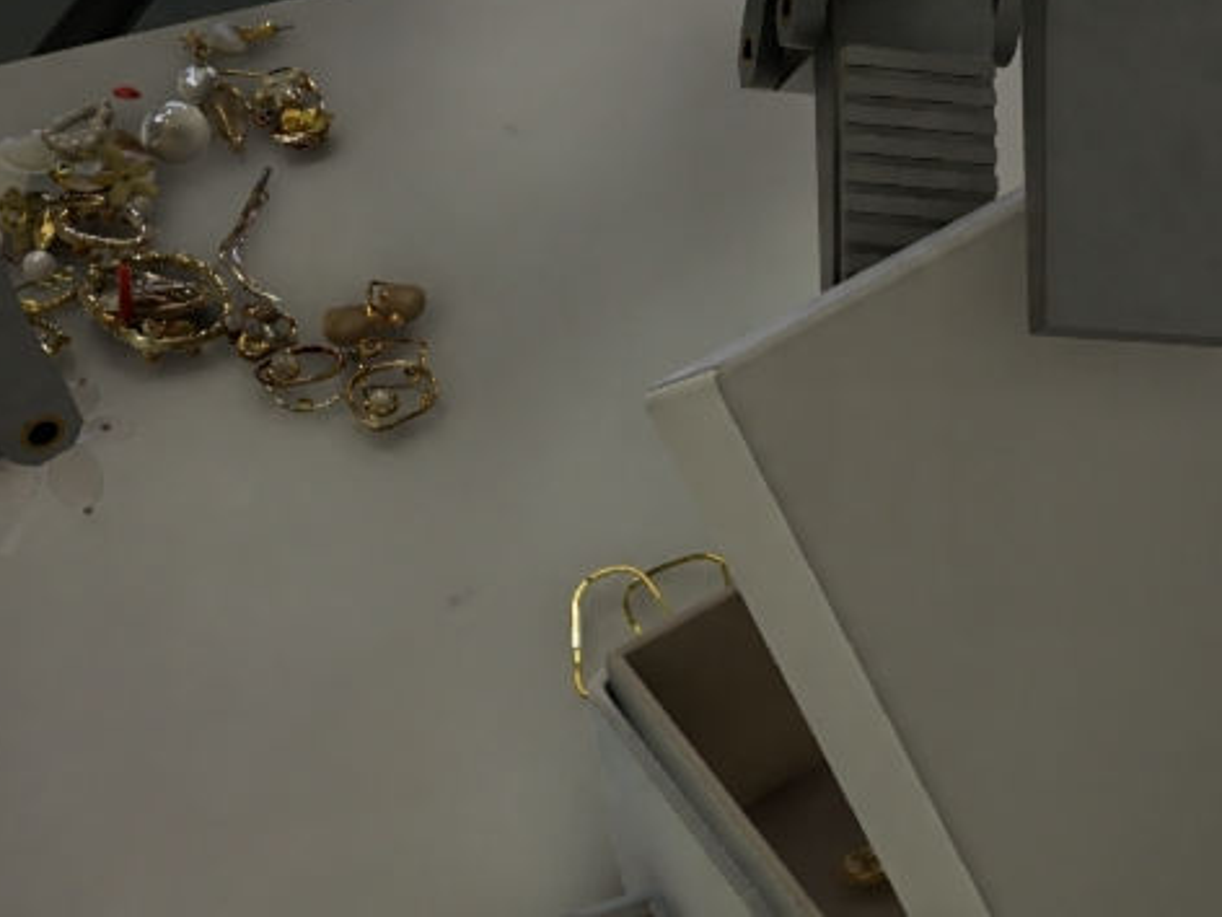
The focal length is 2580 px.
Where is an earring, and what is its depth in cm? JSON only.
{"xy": [66, 224], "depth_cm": 60.0}
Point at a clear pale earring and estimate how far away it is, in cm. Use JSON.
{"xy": [86, 480], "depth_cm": 55.0}
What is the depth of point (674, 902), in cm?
44.4
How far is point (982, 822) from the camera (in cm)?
30.2
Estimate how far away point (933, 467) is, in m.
0.308
